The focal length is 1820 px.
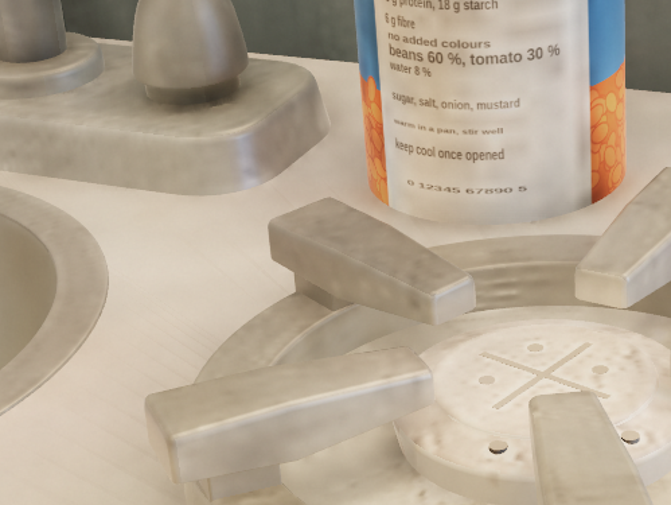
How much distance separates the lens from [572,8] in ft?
1.300

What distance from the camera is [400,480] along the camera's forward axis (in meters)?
0.316

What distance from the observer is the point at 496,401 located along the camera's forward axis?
31.5 cm

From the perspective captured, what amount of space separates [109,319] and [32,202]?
0.068 metres

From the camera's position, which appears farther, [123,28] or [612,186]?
[123,28]

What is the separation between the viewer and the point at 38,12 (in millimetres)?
471

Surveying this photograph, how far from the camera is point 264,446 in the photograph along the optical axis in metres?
0.298

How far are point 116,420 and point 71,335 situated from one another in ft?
0.120

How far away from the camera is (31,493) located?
32.7cm

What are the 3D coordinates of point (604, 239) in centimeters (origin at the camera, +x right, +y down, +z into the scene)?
(5.1, -0.3, 34.6)

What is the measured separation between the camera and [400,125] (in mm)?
413

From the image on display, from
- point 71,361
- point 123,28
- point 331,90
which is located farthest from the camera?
point 123,28

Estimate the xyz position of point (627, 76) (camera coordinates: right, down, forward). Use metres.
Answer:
(0.088, -0.053, 0.545)

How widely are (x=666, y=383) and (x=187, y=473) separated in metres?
0.087

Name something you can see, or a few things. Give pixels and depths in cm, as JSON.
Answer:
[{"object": "tap handle", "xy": [188, 66], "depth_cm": 44.9}]

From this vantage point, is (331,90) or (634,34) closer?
(331,90)

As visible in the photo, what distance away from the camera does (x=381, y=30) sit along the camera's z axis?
0.407 meters

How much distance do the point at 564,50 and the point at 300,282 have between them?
84 millimetres
